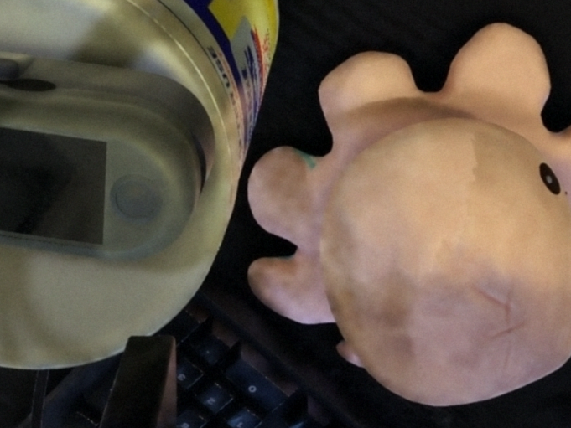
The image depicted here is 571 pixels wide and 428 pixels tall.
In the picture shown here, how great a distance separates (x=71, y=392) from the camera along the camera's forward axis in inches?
19.23

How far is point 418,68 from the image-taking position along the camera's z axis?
44.1cm

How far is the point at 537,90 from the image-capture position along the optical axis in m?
0.42

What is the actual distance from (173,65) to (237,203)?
0.802 feet

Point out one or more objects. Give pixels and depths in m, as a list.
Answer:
- small grey gadget [49,134]: 0.202 m

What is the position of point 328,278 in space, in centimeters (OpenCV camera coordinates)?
(1.7, 2.6, 40.4)

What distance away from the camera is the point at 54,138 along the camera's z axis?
20.2cm

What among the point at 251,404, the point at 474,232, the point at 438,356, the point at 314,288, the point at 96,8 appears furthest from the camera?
the point at 251,404

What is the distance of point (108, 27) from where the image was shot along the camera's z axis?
0.747ft

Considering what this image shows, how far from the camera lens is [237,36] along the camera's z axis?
301mm

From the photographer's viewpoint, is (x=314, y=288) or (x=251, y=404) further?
(x=251, y=404)

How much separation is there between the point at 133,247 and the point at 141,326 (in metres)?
0.05

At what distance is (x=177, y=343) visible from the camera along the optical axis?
1.538ft

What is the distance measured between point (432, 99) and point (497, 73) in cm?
2.9

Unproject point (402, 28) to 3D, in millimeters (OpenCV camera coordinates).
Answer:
(51, -81, 434)

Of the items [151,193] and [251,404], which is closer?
[151,193]

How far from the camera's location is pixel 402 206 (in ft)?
1.20

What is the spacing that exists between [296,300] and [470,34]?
141 millimetres
